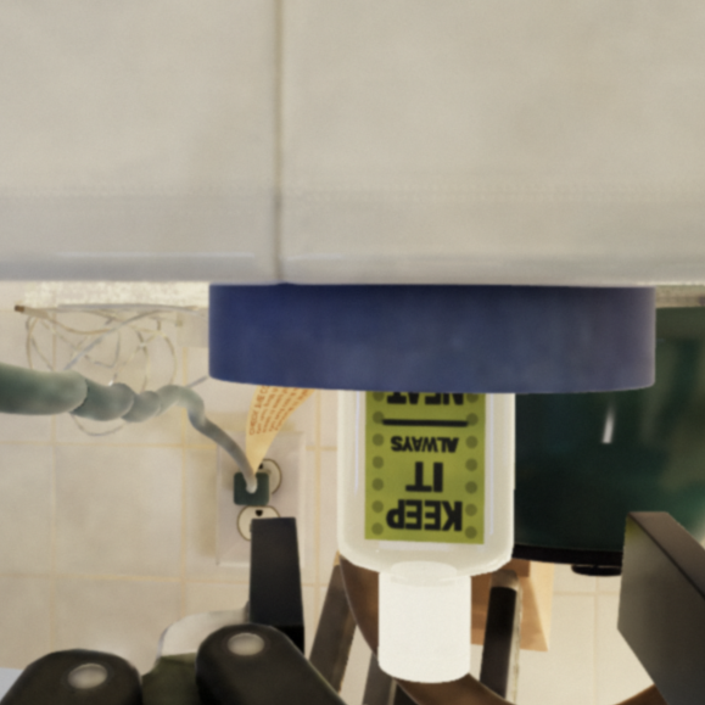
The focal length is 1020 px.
the spot at <661, 43> lateral position vs fingertips (centimeters; use signs: + is left) = -4.1
side offset from the jaws to the spot at <481, 169> (centimeters; count left as positive) = -0.9
the spot at <320, 102> side relative to gripper (left/right) = left
TCP to the spot at <320, 102> along tool axis (centimeters) = 4.1
